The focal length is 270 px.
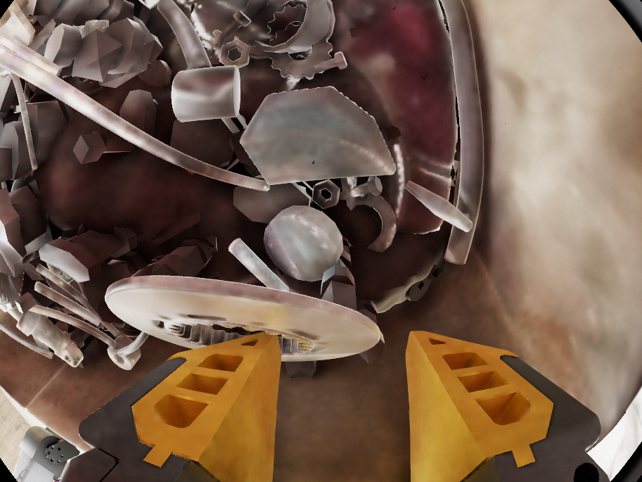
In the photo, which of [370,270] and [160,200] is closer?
[160,200]

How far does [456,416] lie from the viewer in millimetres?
40

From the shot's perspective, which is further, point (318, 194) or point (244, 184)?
point (318, 194)

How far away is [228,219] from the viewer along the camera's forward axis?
12.1cm

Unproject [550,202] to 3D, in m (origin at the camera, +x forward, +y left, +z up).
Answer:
(0.076, -0.087, 0.014)

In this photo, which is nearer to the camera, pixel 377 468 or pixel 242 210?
pixel 377 468

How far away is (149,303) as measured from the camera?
0.06 m

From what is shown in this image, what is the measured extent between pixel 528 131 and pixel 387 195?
81 mm

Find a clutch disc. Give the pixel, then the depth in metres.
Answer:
(337, 326), 0.069 metres

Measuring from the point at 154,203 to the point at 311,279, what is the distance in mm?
77

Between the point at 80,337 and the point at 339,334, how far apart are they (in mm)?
159

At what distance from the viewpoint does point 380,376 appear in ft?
0.40

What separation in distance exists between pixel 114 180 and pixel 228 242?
0.06 meters

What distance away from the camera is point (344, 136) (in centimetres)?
9.6

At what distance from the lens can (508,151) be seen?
101 millimetres

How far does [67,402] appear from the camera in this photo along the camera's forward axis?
3.50 inches

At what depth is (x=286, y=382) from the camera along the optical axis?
125 mm

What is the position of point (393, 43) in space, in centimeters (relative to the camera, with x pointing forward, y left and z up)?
(12.0, -4.0, 11.0)
